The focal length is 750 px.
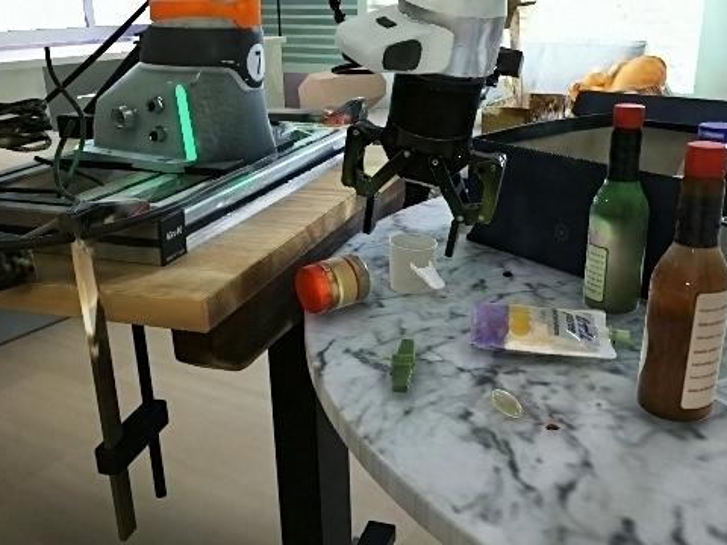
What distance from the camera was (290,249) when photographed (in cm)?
70.7

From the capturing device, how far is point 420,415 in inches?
19.85

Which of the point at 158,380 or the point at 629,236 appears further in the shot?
the point at 158,380

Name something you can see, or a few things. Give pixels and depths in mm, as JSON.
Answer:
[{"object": "red capped brown sauce bottle", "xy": [682, 330], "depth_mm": 461}, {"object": "green sauce bottle", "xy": [627, 232], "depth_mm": 618}, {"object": "food packet", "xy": [574, 341], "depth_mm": 570}, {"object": "red capped spice jar", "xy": [350, 280], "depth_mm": 658}]

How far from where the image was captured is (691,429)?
479 mm

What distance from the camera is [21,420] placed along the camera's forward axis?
1952 millimetres

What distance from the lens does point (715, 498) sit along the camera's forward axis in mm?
413

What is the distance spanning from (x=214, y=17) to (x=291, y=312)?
1.000 feet

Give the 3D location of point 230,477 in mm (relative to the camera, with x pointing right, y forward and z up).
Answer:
(-295, 1694, -458)

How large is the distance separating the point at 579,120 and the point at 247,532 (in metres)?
1.049

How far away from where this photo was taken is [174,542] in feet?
4.918

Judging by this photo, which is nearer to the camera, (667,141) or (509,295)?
(509,295)

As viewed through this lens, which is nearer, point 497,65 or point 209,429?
point 497,65

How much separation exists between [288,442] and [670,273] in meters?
0.566

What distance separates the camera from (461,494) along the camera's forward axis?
1.391 ft

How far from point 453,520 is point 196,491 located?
1.358 m

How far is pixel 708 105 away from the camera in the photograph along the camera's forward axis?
34.97 inches

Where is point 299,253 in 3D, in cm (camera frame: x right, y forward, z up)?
(-6.2, 72.9, 1.8)
